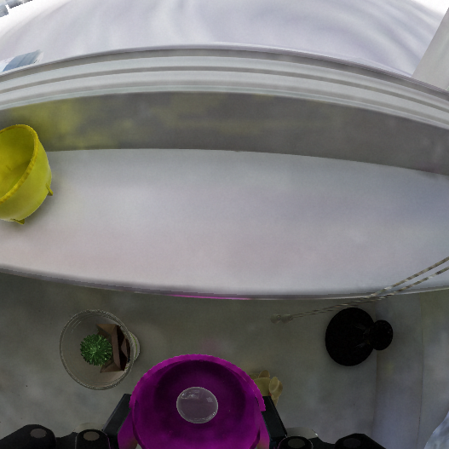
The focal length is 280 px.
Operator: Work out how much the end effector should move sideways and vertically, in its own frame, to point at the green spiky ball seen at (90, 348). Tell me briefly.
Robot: The gripper should go 13 cm left and 3 cm down.
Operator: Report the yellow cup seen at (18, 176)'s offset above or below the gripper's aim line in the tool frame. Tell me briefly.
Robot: Move 13 cm up.
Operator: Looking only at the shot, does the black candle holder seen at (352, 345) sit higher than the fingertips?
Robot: Yes.
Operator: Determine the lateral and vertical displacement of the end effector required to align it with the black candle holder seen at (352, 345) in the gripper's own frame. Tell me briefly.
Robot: Move the gripper 22 cm right and 7 cm down.
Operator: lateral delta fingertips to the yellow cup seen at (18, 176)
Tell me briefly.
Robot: It's 13 cm left.
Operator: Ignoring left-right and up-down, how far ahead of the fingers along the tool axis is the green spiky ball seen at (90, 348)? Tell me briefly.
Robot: Estimated 17 cm.
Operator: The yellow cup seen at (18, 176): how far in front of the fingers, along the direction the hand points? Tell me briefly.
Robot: Estimated 3 cm.
